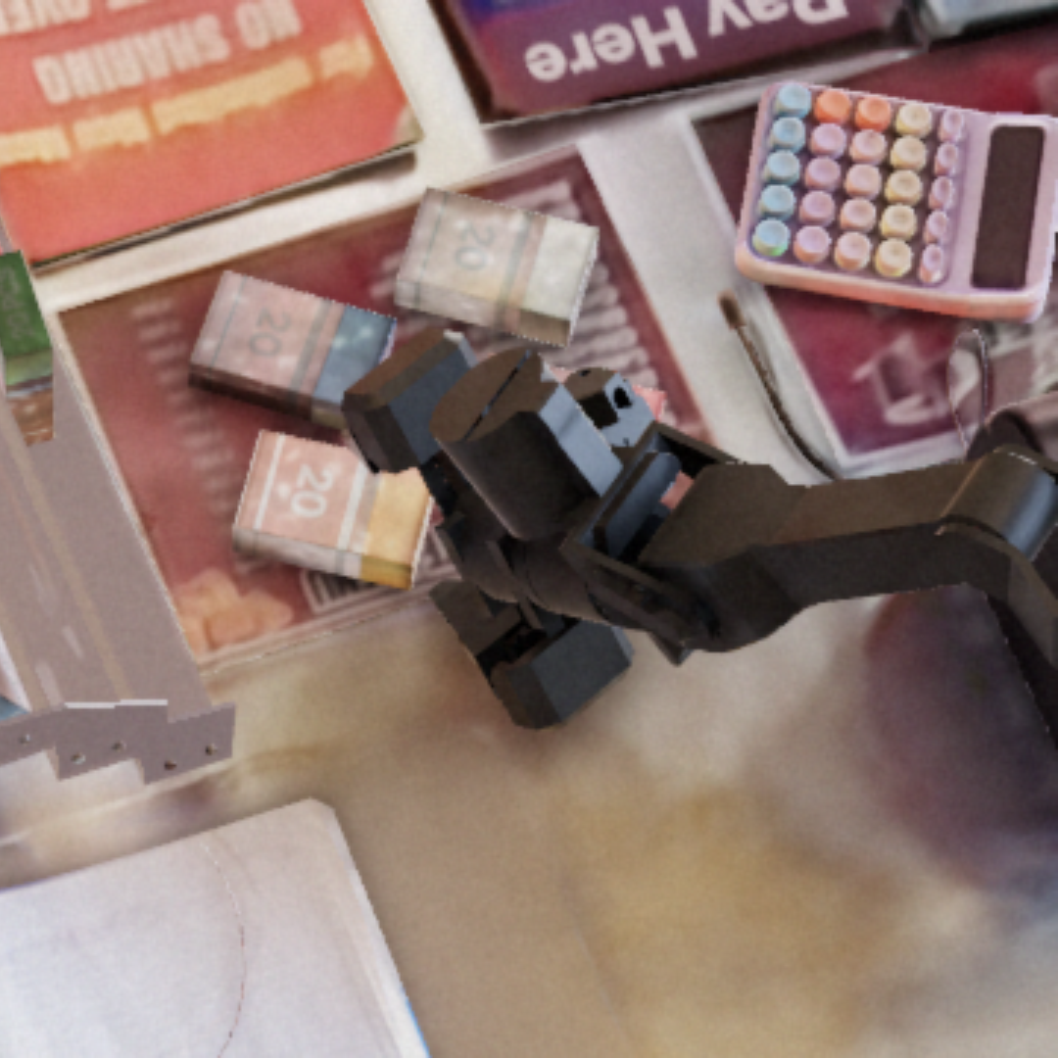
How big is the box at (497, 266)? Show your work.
Real size ≈ 8.5 cm
Endpoints: (408, 244), (584, 288)
Size in pixels = √((584 − 408)² + (288 − 244)²) = 181 px
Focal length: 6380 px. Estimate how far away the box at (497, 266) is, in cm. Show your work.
Depth = focal length × real size / size in pixels = 6380 × 8.5 / 181 = 299.6 cm
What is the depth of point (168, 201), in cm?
305.3
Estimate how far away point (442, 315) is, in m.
3.03
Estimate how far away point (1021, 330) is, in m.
3.03
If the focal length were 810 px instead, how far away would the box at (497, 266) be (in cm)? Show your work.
Depth = focal length × real size / size in pixels = 810 × 8.5 / 181 = 38.0 cm
